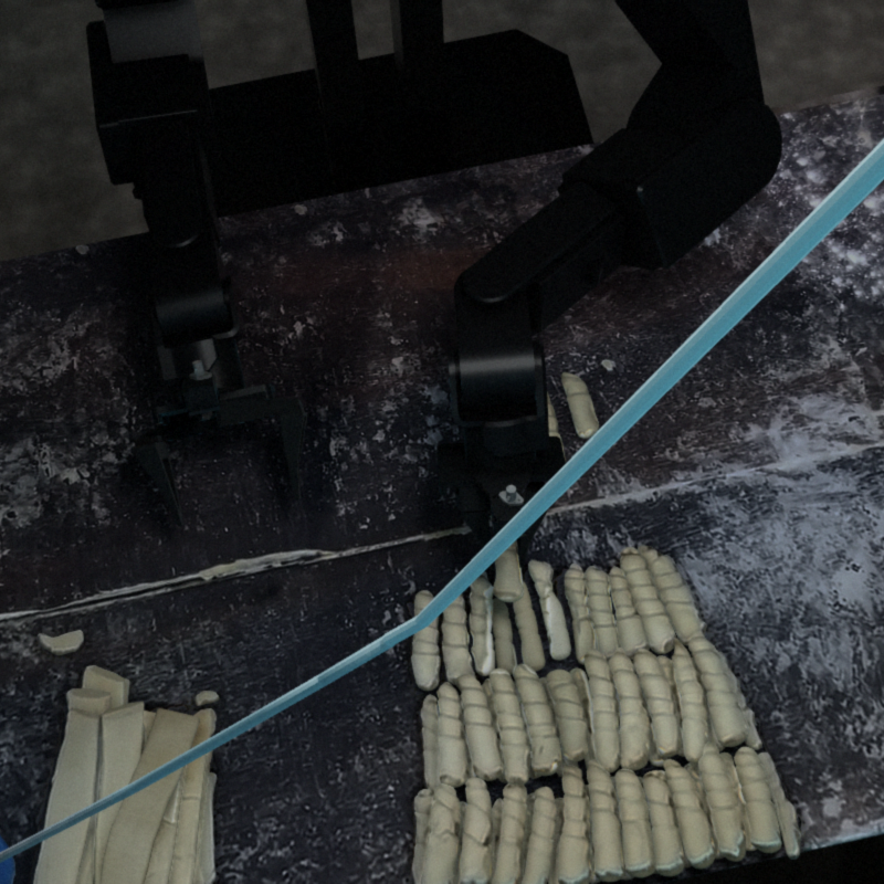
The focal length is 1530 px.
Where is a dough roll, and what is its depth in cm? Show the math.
Location: (640, 839)
Opposite edges: (628, 770), (642, 877)
Apparent size = √((642 - 628)² + (877 - 770)²) = 108 px
Actual size ≈ 8.6 cm
Distance = focal length · actual size / apparent size = 1530 · 8.6 / 108 = 121.8 cm
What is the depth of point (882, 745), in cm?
130.1
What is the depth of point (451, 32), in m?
2.53
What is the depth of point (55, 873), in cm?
124.9
